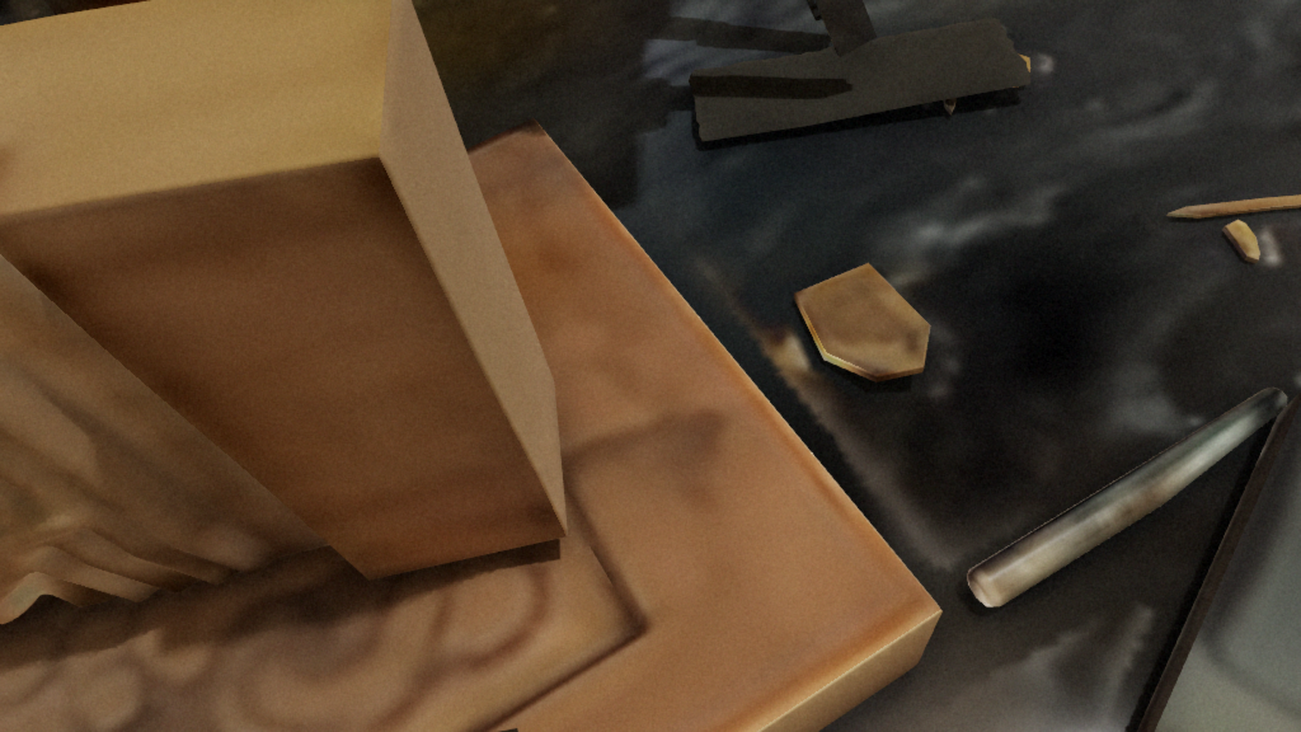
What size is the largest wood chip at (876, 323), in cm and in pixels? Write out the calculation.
Real size ≈ 2.6 cm
Edges: (819, 350), (911, 307)
Size in pixels = sqrt((911 - 819)^2 + (350 - 307)^2) = 102 px
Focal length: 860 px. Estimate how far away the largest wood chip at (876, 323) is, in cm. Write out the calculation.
Depth = focal length * real size / size in pixels = 860 * 2.6 / 102 = 21.9 cm
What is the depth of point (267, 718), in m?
0.16
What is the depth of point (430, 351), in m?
0.11
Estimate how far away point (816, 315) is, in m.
0.23
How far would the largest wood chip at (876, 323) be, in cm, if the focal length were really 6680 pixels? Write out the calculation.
Depth = focal length * real size / size in pixels = 6680 * 2.6 / 102 = 170.3 cm
